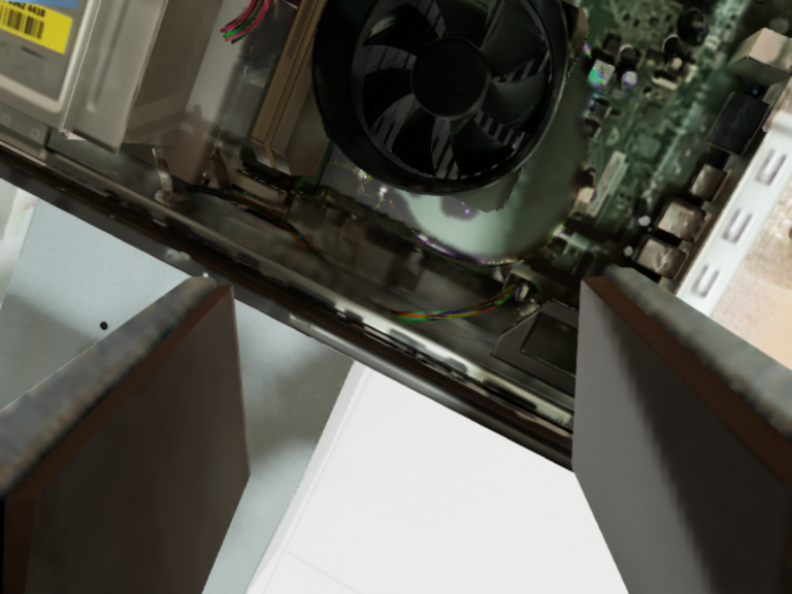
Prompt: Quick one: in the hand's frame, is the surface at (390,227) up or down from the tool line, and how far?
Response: down: 2.8 cm

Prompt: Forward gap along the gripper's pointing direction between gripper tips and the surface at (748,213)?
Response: 14.8 cm

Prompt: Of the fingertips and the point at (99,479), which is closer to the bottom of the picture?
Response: the point at (99,479)

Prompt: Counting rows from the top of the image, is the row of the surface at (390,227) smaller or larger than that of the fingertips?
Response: smaller

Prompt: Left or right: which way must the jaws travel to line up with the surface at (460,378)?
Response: right

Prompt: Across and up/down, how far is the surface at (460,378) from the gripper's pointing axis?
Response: right: 2.3 cm; down: 7.7 cm

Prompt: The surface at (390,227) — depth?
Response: 35.6 cm

